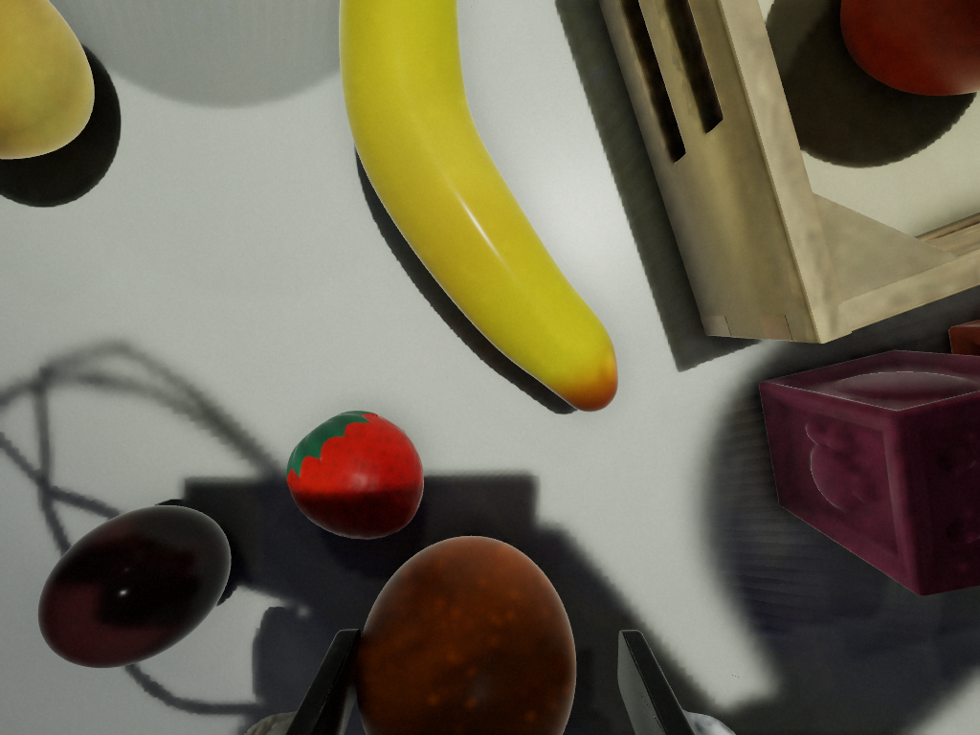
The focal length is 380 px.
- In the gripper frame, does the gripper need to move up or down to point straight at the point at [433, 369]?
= up
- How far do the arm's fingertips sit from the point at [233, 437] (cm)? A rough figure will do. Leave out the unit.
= 13
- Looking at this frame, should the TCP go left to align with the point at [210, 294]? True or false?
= True.
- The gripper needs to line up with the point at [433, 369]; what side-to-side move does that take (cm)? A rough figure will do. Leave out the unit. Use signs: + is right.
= -2
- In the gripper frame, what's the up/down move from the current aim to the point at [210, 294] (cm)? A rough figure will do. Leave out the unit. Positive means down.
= -12
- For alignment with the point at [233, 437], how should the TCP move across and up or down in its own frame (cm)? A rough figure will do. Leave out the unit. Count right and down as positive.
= [-11, -6]
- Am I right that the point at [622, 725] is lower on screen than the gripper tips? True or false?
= True.
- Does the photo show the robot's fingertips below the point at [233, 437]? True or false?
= True.
